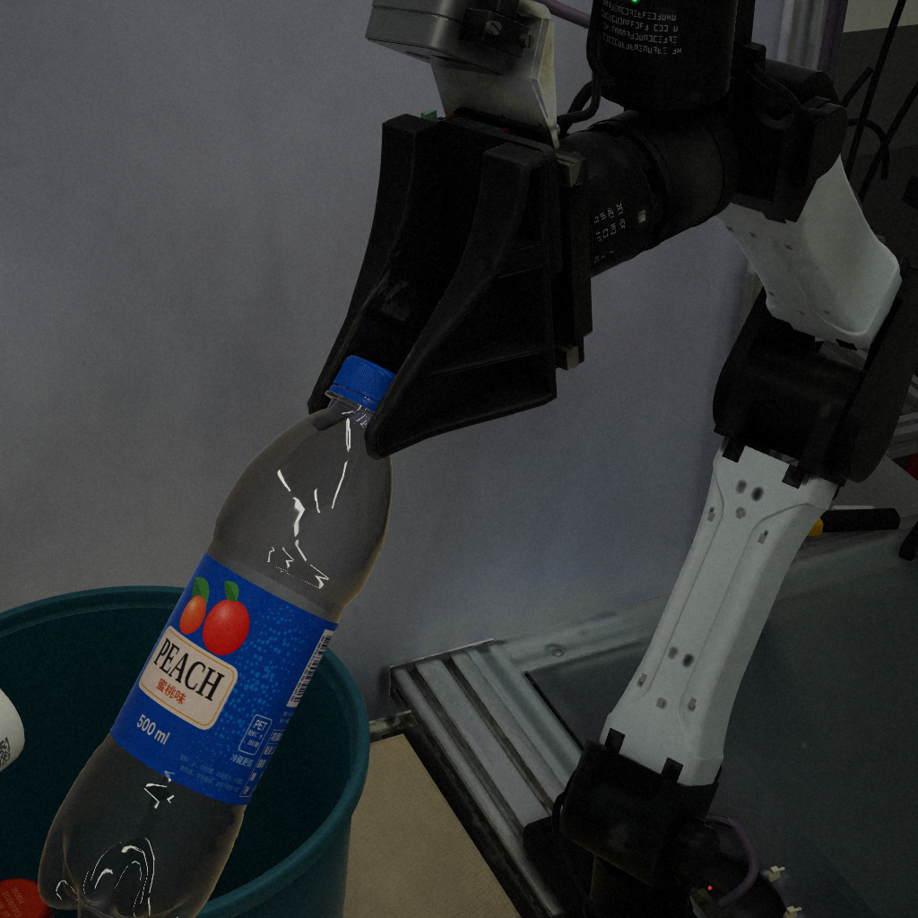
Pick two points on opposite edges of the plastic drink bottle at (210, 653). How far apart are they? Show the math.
Physical span ≈ 5.7 cm
Endpoints: (163, 629), (300, 698)
Span in pixels = √((300 - 163)² + (698 - 629)²) = 153 px
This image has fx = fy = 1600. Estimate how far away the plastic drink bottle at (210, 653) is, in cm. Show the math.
Distance from the camera = focal length · physical span / span in pixels = 1600 · 5.7 / 153 = 59.6 cm
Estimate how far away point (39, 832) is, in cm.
91.4
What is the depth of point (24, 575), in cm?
105.6
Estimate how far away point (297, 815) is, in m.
0.896
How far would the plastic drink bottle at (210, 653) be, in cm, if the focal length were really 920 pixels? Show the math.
Distance from the camera = focal length · physical span / span in pixels = 920 · 5.7 / 153 = 34.3 cm
